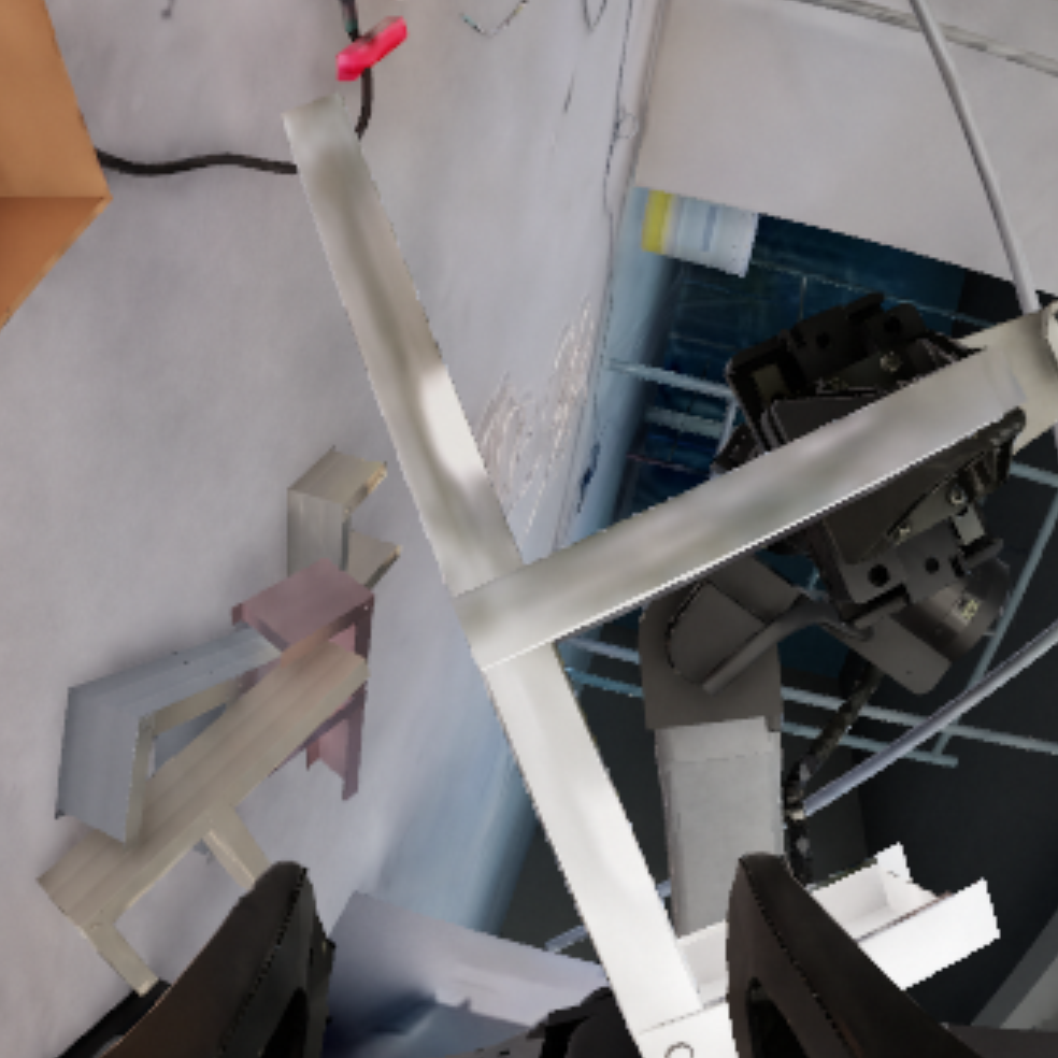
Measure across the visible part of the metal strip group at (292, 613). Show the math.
Actual size ≈ 9.3 cm
Endpoints: (232, 618), (374, 607)
Size in pixels = √((374 − 232)² + (618 − 607)²) = 142 px
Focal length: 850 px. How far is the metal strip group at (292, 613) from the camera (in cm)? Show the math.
Depth = focal length × actual size ÷ size in pixels = 850 × 9.3 ÷ 142 = 55.7 cm
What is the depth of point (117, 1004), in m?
0.481
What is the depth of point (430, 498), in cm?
17.3
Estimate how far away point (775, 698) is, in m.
0.331
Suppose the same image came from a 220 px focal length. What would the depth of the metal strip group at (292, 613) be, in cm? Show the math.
Depth = focal length × actual size ÷ size in pixels = 220 × 9.3 ÷ 142 = 14.4 cm
